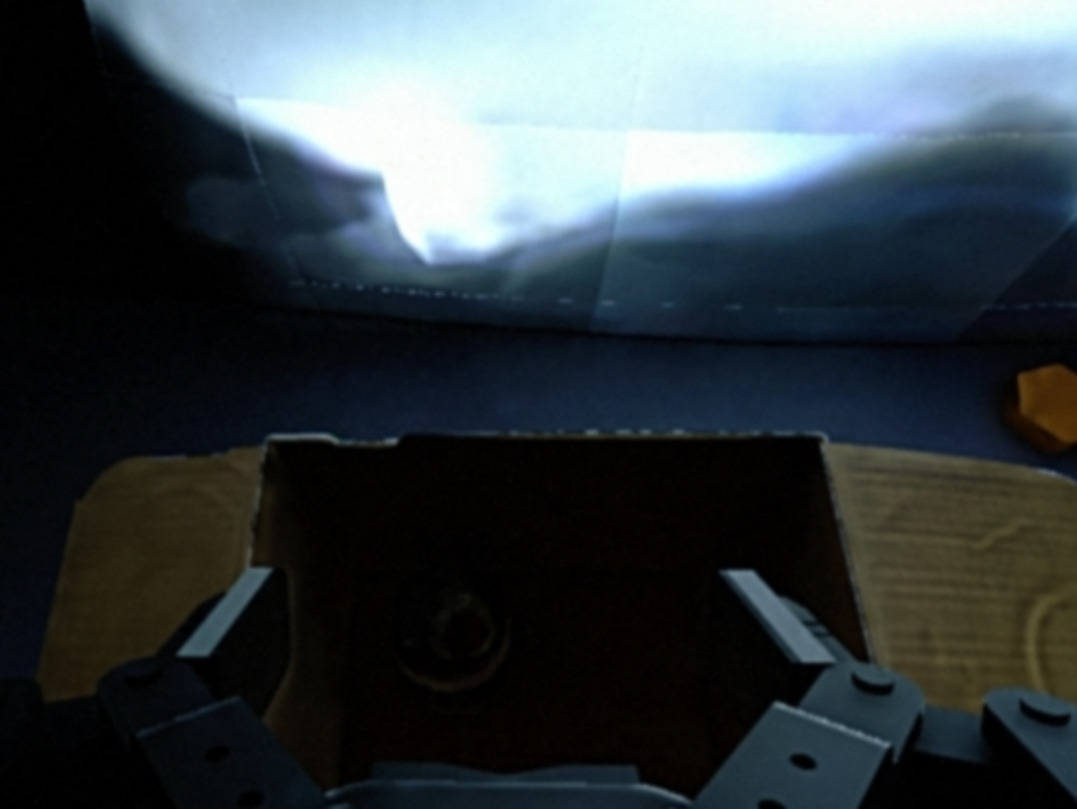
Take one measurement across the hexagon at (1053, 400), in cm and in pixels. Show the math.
True size ≈ 5.0 cm
Opposite edges: (1045, 367), (1065, 450)
Apparent size = √((1065 - 1045)² + (450 - 367)²) = 85 px
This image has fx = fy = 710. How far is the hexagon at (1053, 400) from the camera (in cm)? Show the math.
Depth = focal length · true size / apparent size = 710 · 5.0 / 85 = 41.8 cm
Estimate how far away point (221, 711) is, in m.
0.083
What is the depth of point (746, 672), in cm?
12.3
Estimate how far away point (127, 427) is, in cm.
42.8
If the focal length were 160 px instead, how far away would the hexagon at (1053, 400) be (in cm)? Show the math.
Depth = focal length · true size / apparent size = 160 · 5.0 / 85 = 9.4 cm
